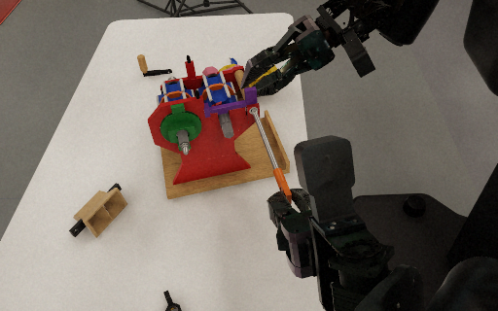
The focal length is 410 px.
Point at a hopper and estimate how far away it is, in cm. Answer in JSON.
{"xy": [103, 211], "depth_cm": 77.6}
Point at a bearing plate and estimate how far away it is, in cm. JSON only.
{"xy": [180, 119], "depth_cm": 71.1}
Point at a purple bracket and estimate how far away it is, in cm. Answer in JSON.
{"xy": [253, 92], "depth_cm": 71.3}
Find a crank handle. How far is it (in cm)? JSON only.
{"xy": [147, 74], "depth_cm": 111.7}
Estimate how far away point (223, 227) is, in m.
0.768
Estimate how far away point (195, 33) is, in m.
1.267
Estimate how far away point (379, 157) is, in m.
1.914
